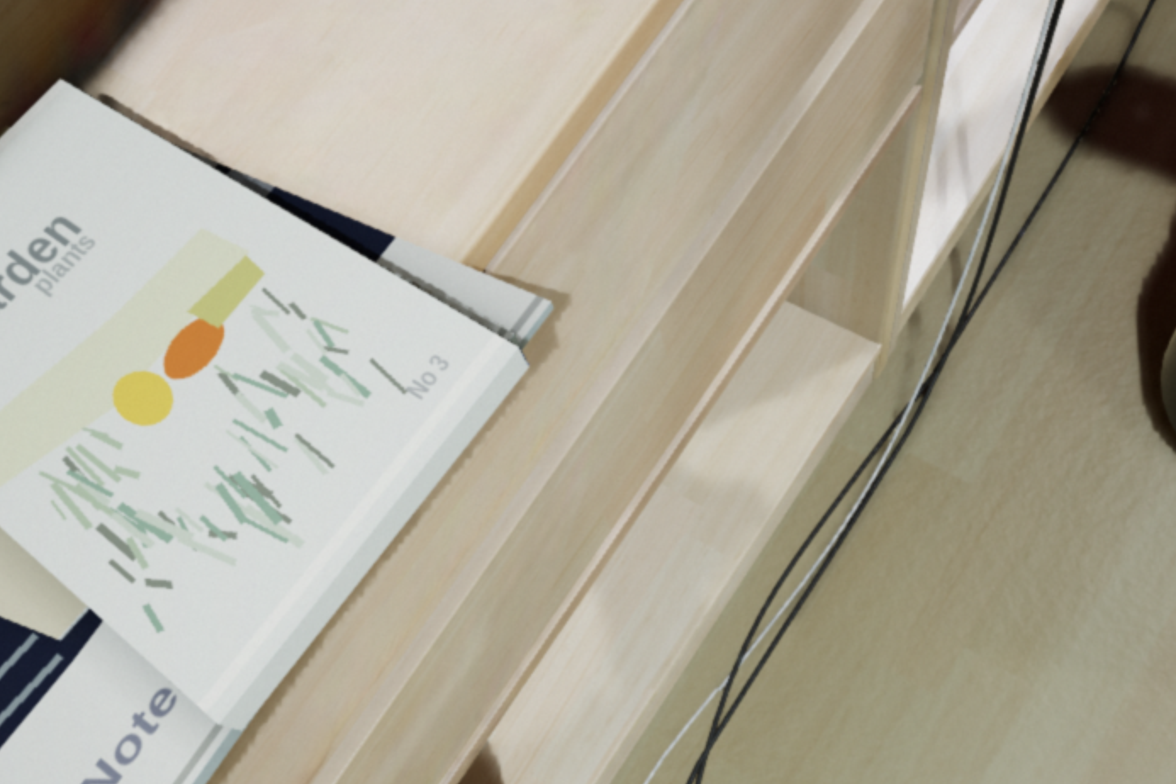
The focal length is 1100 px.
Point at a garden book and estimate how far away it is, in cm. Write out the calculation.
Pixel: (229, 340)
Opposite edges: (14, 539), (303, 220)
Apparent span = sqrt((303 - 14)^2 + (539 - 220)^2) = 430 px
Real span: about 12.6 cm
Distance from the camera = focal length * real span / apparent span = 1100 * 12.6 / 430 = 32.2 cm
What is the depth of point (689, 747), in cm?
103.4
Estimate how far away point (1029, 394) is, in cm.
107.8
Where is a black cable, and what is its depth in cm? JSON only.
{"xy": [1041, 65], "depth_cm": 77.4}
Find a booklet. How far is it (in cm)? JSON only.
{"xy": [51, 722], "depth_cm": 31.3}
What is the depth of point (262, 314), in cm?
32.7
